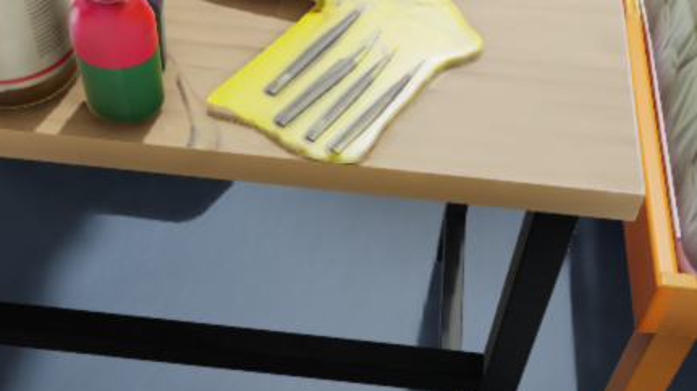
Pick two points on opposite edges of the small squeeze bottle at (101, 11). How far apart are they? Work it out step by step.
Actual size: about 4.4 cm
Endpoints: (68, 20), (146, 1)
Size in the image = sqrt((146 - 68)^2 + (20 - 1)^2) = 80 px
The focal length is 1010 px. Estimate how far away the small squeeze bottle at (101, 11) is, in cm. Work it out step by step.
Depth = focal length * actual size / size in the image = 1010 * 4.4 / 80 = 55.5 cm
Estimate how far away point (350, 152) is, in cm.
60.0
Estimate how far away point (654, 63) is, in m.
1.27
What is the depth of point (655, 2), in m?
1.31
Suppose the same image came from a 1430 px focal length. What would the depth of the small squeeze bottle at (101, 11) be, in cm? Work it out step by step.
Depth = focal length * actual size / size in the image = 1430 * 4.4 / 80 = 78.7 cm
